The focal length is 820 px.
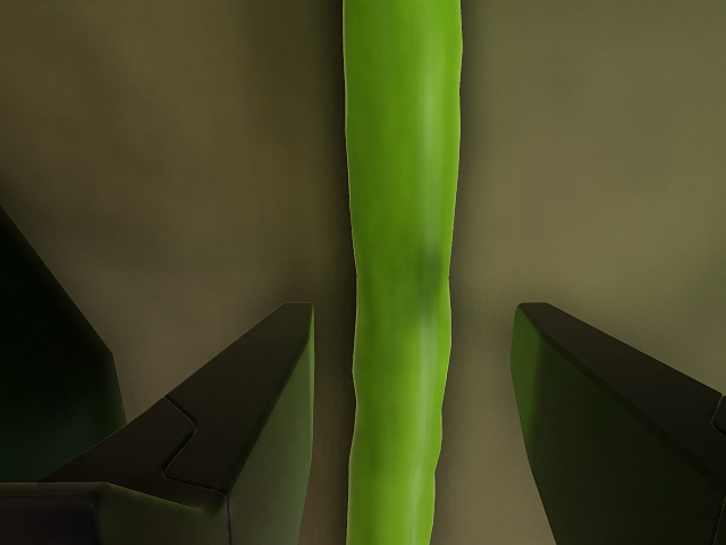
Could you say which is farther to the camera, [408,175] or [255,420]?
[408,175]

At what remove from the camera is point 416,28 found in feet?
0.338

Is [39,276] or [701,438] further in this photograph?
[39,276]

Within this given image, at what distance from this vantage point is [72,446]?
0.345 ft

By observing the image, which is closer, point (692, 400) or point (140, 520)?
point (140, 520)

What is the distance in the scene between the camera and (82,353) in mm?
106

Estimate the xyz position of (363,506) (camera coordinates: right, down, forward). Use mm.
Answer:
(0, 37, 130)

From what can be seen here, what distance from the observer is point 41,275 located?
10.5 cm

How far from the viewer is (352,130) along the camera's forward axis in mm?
110

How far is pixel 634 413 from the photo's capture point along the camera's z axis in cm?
7.4

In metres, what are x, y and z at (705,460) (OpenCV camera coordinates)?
(0.027, 0.015, 0.065)

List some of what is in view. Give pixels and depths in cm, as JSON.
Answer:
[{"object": "long green vegetable", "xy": [394, 151], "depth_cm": 10.8}]

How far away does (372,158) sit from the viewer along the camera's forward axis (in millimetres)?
109

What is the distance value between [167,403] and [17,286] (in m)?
0.039

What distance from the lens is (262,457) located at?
2.82 inches

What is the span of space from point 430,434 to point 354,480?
0.62 inches

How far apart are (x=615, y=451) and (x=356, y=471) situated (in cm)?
5.9

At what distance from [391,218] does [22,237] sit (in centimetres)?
4.8
